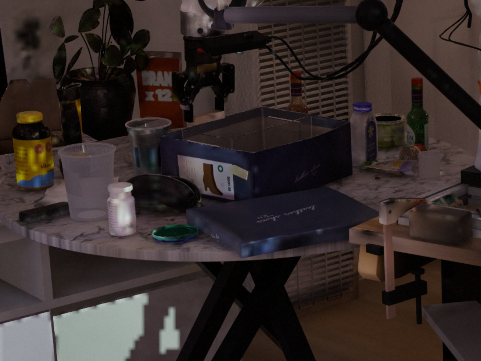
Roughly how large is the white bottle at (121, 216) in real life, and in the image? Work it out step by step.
Actual size ≈ 8.5 cm
Edge pixels: (120, 192), (123, 236)
Size in the image = √((123 − 120)² + (236 − 192)²) = 44 px
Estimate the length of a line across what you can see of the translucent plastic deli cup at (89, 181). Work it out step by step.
Actual size ≈ 9.6 cm
Edge pixels: (64, 181), (113, 181)
Size in the image = 113 − 64 = 49 px
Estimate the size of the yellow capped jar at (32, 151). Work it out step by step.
Actual size ≈ 14.3 cm
Edge pixels: (30, 123), (36, 190)
Size in the image = √((36 − 30)² + (190 − 123)²) = 67 px
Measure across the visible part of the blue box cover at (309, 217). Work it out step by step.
Actual size ≈ 32.1 cm
Edge pixels: (208, 234), (371, 208)
Size in the image = √((371 − 208)² + (234 − 208)²) = 165 px
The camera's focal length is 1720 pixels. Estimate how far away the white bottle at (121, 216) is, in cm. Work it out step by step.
Depth = focal length × actual size / size in the image = 1720 × 8.5 / 44 = 332.3 cm
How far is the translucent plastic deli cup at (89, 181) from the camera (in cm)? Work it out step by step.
Depth = focal length × actual size / size in the image = 1720 × 9.6 / 49 = 337.0 cm
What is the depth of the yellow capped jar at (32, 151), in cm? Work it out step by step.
Depth = focal length × actual size / size in the image = 1720 × 14.3 / 67 = 367.1 cm
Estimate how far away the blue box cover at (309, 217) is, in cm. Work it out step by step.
Depth = focal length × actual size / size in the image = 1720 × 32.1 / 165 = 334.6 cm
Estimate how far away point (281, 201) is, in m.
3.39
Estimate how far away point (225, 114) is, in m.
4.90
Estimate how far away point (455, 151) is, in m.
3.84
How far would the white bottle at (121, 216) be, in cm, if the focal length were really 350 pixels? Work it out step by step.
Depth = focal length × actual size / size in the image = 350 × 8.5 / 44 = 67.6 cm
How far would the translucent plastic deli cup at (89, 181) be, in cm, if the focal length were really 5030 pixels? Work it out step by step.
Depth = focal length × actual size / size in the image = 5030 × 9.6 / 49 = 985.5 cm
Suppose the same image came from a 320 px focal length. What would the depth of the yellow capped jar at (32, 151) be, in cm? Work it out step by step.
Depth = focal length × actual size / size in the image = 320 × 14.3 / 67 = 68.3 cm
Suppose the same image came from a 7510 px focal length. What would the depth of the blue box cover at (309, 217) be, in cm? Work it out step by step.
Depth = focal length × actual size / size in the image = 7510 × 32.1 / 165 = 1461.0 cm
